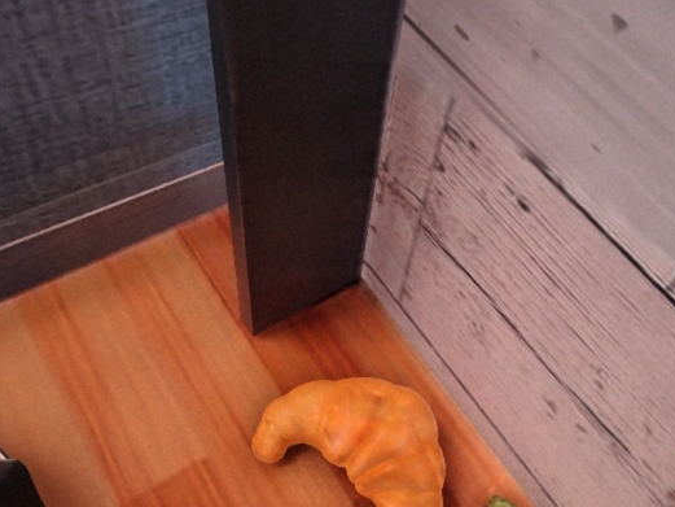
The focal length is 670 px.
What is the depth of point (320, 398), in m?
0.213
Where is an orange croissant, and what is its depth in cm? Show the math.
Pixel: (406, 473)
Edge pixels: (274, 400), (445, 467)
Apparent size = sqrt((445 - 274)^2 + (467 - 400)^2) = 184 px
Physical size: about 5.8 cm
Depth = focal length * physical size / apparent size = 670 * 5.8 / 184 = 21.1 cm
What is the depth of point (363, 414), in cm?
20.8
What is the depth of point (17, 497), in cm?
4.9
